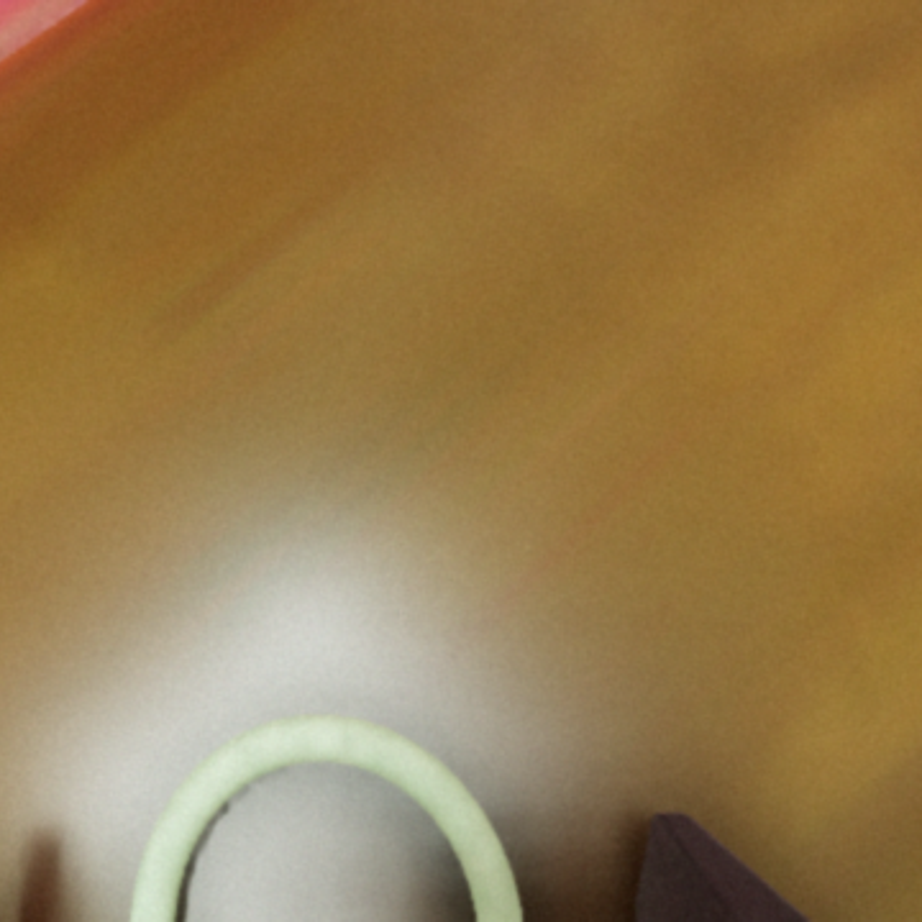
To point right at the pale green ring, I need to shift 0.002 meters left and 0.004 meters up.
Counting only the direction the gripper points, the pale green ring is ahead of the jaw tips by 0.015 meters.
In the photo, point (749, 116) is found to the right of the gripper.
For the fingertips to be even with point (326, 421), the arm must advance 0.046 meters.
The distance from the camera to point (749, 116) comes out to 0.136 meters.
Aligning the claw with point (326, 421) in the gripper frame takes 0.001 meters right and 0.026 meters up.
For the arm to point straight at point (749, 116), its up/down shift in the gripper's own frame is 0.059 meters up.
